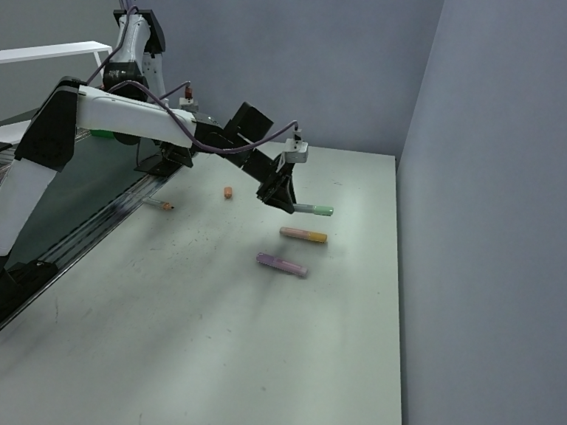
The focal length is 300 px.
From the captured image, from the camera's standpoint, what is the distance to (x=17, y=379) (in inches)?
19.30

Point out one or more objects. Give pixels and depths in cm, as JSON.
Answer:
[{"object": "pinkish pen", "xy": [295, 232], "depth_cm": 75.4}, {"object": "pink purple pen", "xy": [297, 269], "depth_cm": 65.8}]

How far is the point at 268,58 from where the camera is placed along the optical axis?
106.9 centimetres

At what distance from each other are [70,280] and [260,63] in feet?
2.923

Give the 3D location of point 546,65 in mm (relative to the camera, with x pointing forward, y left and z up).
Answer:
(264, -229, 128)

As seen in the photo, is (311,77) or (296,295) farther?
(311,77)

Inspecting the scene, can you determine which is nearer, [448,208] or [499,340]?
[499,340]

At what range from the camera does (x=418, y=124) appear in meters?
0.880

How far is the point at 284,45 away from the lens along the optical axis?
3.373 ft

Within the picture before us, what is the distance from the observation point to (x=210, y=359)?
51.6 cm

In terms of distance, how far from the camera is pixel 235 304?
605mm

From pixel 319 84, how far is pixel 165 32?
0.605 meters

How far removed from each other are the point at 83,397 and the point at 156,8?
3.928 ft

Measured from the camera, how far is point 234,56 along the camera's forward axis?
1100 mm

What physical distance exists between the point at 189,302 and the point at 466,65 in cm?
66.3

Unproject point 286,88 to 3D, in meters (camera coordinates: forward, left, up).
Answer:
(1.111, -0.012, 0.455)

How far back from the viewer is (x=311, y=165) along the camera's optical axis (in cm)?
106.3

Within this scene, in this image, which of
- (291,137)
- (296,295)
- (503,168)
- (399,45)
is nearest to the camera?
(503,168)
